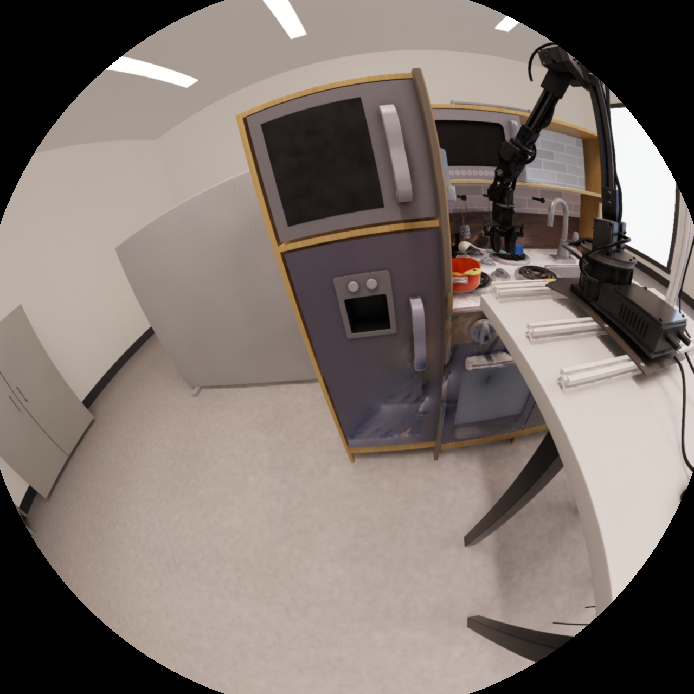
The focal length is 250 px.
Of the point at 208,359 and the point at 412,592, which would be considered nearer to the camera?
the point at 412,592

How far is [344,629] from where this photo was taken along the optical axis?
1.277 feet

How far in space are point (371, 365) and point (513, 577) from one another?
77.5 cm

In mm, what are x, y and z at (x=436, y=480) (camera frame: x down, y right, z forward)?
(457, 307, 748)

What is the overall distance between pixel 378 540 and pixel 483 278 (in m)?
0.80

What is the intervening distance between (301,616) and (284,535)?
296 millimetres

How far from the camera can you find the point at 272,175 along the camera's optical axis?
0.36 metres

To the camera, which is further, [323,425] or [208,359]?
[208,359]

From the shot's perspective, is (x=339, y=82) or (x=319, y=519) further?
(x=319, y=519)

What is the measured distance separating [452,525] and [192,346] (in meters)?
1.44

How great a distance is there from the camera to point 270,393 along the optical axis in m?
1.29

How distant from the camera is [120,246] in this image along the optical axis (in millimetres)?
867

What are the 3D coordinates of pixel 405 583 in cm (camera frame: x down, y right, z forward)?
(67.7, 16.9, 48.9)

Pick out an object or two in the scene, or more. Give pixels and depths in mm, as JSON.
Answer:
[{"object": "gray fridge door", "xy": [361, 315], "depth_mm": 567}, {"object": "freezer door", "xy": [383, 178], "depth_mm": 351}]

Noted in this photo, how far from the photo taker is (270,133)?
308 millimetres

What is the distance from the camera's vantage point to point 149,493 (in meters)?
0.83

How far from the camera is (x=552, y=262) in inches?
22.77

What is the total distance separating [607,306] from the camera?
0.20 m
